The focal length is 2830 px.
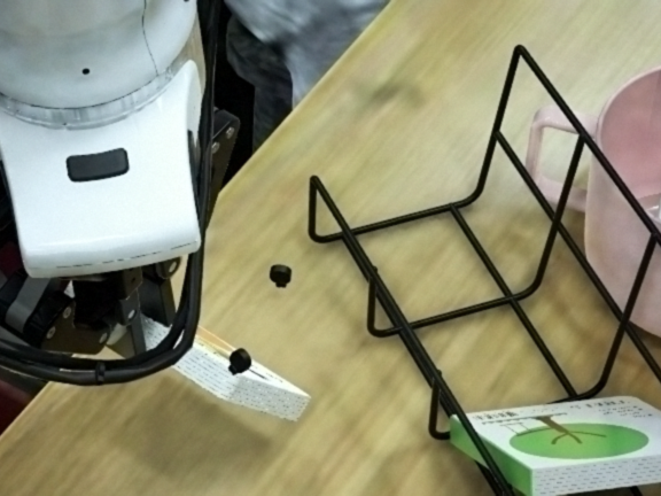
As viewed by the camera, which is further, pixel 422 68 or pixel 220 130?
pixel 422 68

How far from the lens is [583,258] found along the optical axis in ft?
4.332

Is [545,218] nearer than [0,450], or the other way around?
[0,450]

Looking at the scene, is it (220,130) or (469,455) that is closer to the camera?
(220,130)

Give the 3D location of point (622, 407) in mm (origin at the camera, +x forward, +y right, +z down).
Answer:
(1293, 134, 73)

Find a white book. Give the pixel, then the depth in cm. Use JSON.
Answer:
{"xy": [590, 436], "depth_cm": 124.4}

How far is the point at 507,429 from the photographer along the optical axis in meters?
1.260

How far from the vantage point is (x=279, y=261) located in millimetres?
1372

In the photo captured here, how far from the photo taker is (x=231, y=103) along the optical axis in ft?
8.167

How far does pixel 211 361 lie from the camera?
1187 millimetres

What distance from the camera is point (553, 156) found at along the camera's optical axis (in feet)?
4.727

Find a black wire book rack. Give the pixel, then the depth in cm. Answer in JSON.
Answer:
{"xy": [402, 328], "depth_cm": 134.2}

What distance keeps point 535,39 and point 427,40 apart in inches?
2.29

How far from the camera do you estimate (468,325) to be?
1.355 m

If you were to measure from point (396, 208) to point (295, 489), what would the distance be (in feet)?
0.619

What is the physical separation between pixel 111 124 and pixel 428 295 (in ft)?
1.283

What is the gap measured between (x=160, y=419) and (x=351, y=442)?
0.290ft

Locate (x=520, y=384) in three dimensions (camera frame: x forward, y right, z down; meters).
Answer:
(1.332, 0.089, 0.064)

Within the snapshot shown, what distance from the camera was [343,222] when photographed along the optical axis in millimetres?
1319
